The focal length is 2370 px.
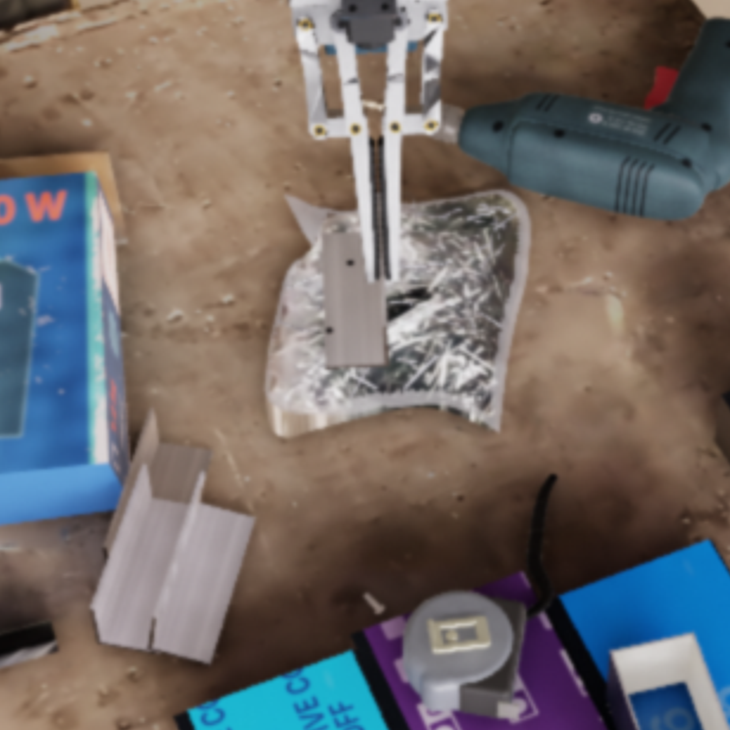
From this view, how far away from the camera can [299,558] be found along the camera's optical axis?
127.6 centimetres

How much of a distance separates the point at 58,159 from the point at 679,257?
0.382 metres

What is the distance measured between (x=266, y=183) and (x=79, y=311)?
181mm

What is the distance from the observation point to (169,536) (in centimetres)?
128.1

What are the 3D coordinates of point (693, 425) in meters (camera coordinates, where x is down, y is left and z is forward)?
(0.034, -0.183, 1.323)

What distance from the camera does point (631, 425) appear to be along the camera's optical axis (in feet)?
4.344

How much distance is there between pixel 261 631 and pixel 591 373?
0.808ft

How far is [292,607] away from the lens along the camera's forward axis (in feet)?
4.125

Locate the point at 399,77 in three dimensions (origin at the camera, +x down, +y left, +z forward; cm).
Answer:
(-14.6, -1.7, 119.6)

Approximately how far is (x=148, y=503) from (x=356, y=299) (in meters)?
0.160

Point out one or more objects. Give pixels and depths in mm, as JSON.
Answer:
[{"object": "blue gray electric drill", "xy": [596, 150], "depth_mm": 1389}]

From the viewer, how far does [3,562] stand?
4.201ft

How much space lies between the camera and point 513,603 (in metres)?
1.176

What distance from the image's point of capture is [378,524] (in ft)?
4.226

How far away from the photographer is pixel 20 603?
1264 mm
